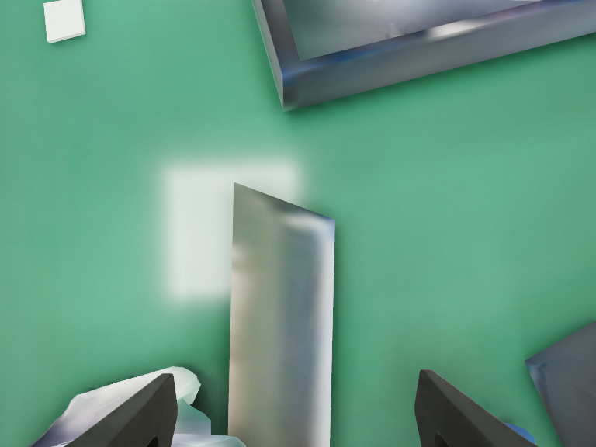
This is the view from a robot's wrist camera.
How far back from the lens is the flat white square at <59, 19> (metres)? Return JSON.
Answer: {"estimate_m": 0.164}
Judging from the image, how far is the flat white square at <59, 19> from the grey rectangular bar at <266, 363> (metres)? Return JSON.
Answer: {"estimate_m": 0.160}
Check whether the distance from the camera to the spot at pixel <132, 33> is below 0.4 m. Return JSON.
Answer: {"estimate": true}
How far away from the viewer does the grey rectangular bar at <266, 363> sit (metres)? Return JSON.
Answer: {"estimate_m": 0.146}
Depth to the spot at pixel <518, 103>, please. I need it in metres. Return JSON.
Answer: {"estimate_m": 0.169}
